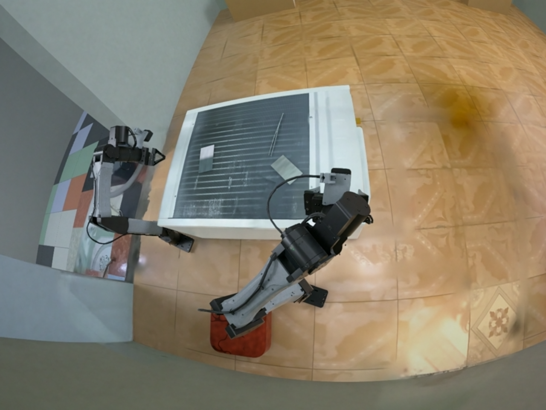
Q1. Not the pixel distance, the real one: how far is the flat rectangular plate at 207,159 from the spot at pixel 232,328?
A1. 56.4 cm.

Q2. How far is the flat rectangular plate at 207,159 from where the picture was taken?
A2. 80.5 cm.

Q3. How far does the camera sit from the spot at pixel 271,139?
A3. 76.4 cm.

